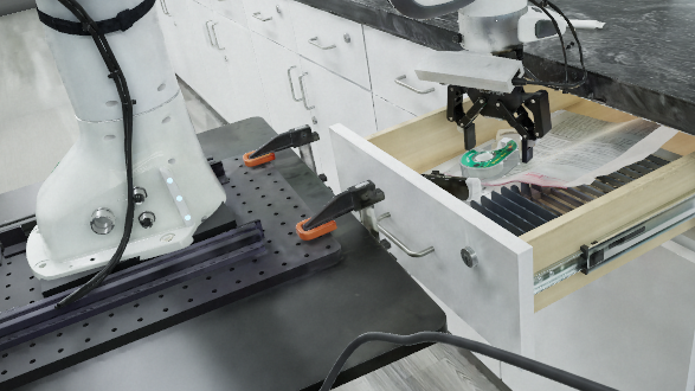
The distance from the camera to the green tape at (490, 161) is 89.9 centimetres.
Given the spot at pixel (169, 275) and the spot at pixel (229, 77), the farther one from the lens is the spot at pixel (229, 77).
Seen from the camera, the spot at pixel (280, 181) lies at a depth of 82.6 centimetres.
From where the picture was taken, the spot at pixel (557, 101) is about 107.0 centimetres away.
The Euclidean distance from the green tape at (490, 161) to the spot at pixel (386, 148) measures 15.3 centimetres.
The spot at pixel (386, 148) sits 94.2 centimetres from the camera.
